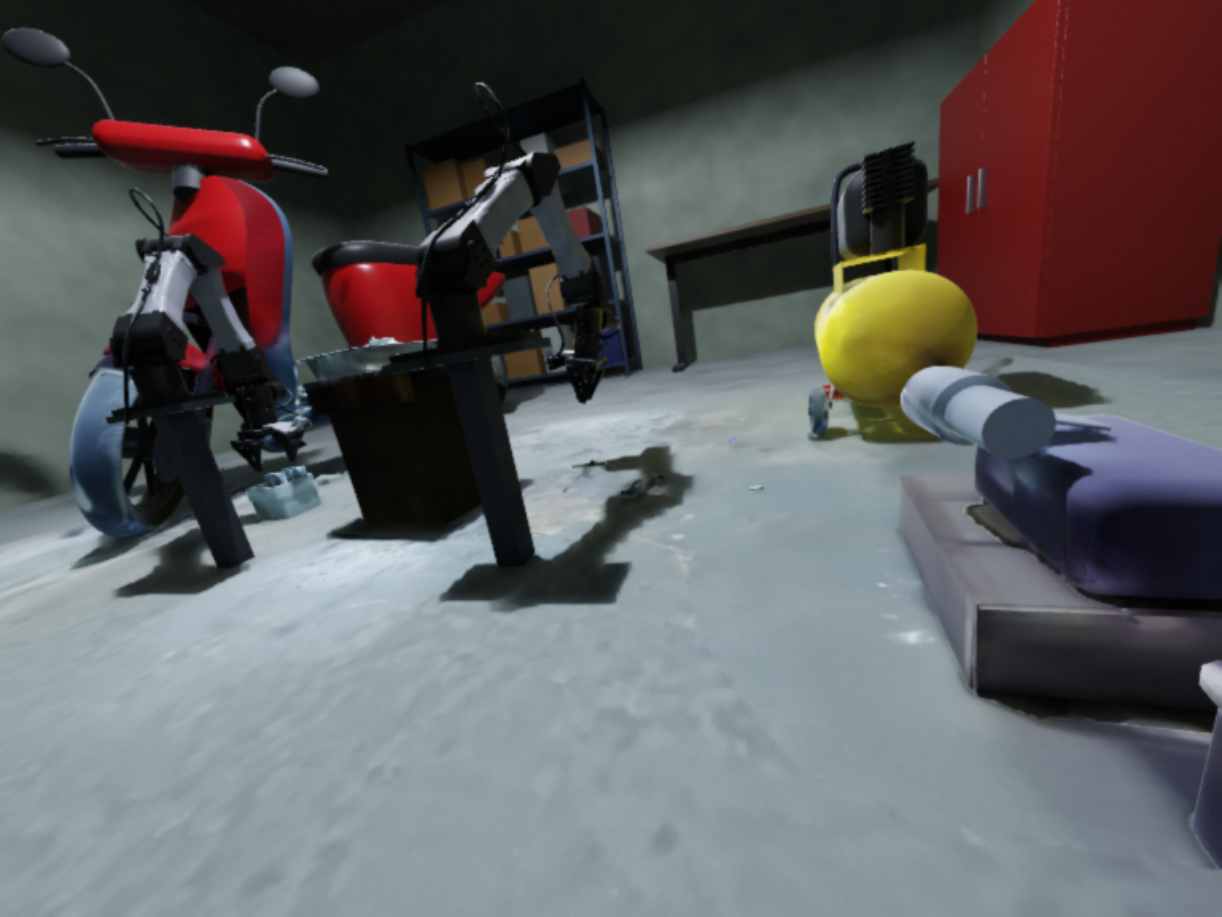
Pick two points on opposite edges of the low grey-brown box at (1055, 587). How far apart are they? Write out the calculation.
Actual span ≈ 21.2 cm
Edge pixels: (1047, 695), (1070, 415)
Apparent span = √((1070 - 1047)² + (695 - 415)²) = 281 px
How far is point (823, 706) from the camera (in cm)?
33.8
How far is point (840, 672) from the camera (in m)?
0.365
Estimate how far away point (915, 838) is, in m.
0.247
